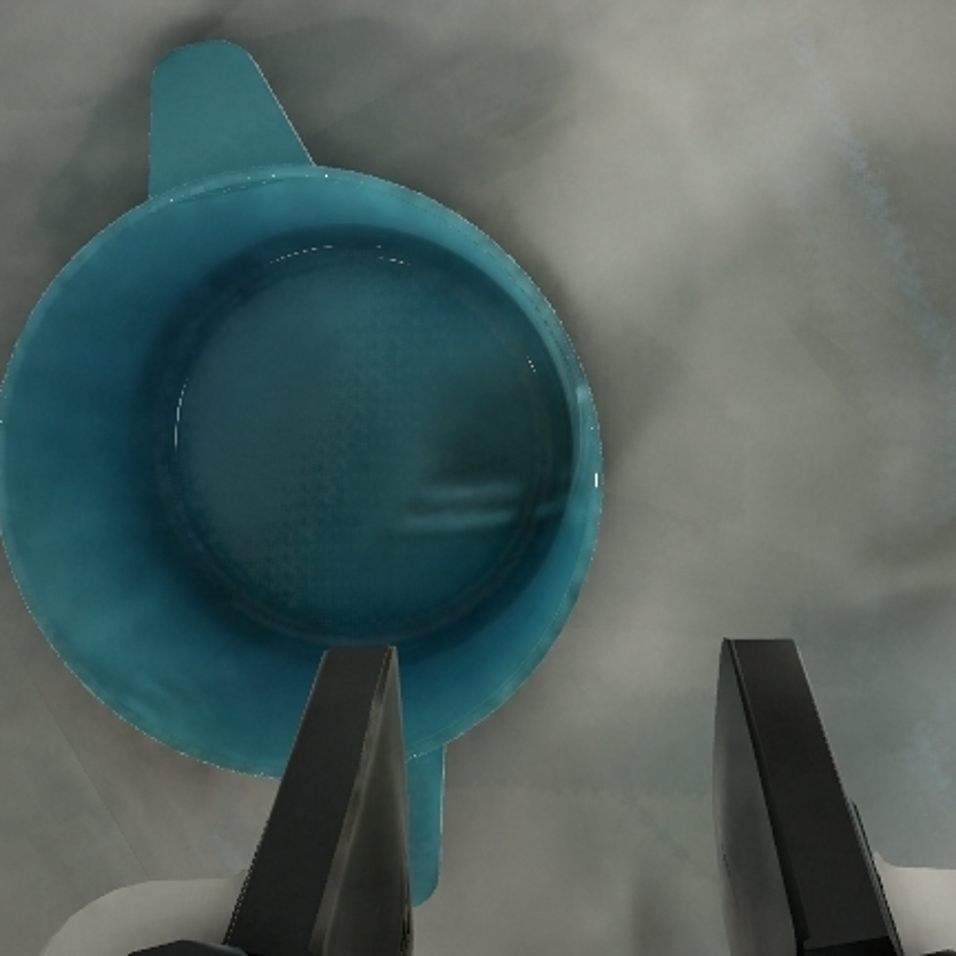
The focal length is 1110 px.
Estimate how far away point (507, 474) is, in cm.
22.0
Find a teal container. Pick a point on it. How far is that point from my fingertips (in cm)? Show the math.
Where the fingertips would meet: at (563, 727), depth ≈ 10.7 cm
Teal container: at (262, 299), depth ≈ 21.6 cm
Ahead = object depth − fingertip depth = 21.6 − 10.7 = 10.9 cm
Right of the fingertips ≈ -5.7 cm
Down from the fingertips ≈ -5.9 cm
Total distance = √(ahead² + right² + down²) = √(10.9² + (-5.7)² + (-5.9)²) = 13.6 cm
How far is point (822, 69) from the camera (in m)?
0.211
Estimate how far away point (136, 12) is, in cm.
15.8
